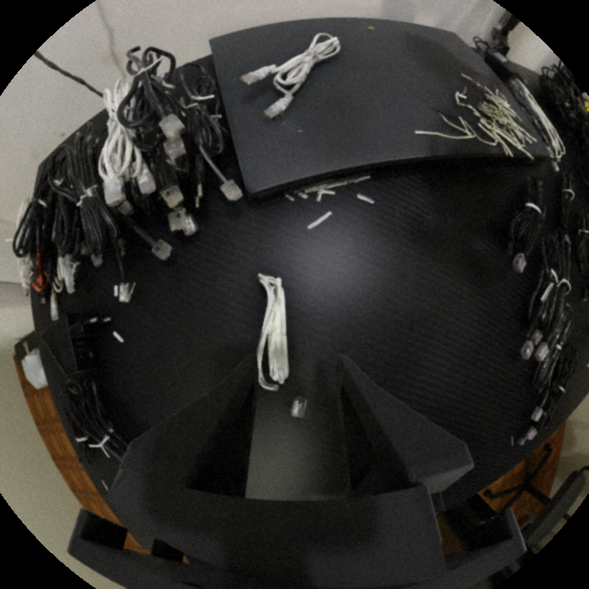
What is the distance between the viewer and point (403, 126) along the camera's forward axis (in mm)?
149

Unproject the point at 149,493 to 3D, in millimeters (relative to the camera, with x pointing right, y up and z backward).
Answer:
(-30, -41, -32)

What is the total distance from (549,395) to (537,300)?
117 mm

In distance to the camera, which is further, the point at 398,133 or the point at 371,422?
the point at 398,133

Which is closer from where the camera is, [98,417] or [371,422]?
[371,422]

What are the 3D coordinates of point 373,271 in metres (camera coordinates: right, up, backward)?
(0.056, 0.017, -0.167)

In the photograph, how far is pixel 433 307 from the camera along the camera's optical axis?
164mm

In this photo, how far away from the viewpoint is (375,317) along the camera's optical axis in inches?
6.50

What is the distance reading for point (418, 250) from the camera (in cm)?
16.6

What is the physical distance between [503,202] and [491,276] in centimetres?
8.3

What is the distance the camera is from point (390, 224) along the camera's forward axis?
6.60 inches

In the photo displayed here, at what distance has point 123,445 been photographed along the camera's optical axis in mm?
149

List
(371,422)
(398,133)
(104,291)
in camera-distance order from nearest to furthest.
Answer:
(371,422) < (398,133) < (104,291)

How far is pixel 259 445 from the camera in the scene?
0.163 meters

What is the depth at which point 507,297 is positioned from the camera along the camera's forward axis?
0.163 m

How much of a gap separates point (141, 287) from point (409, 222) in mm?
217

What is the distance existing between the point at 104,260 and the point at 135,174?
0.350 ft
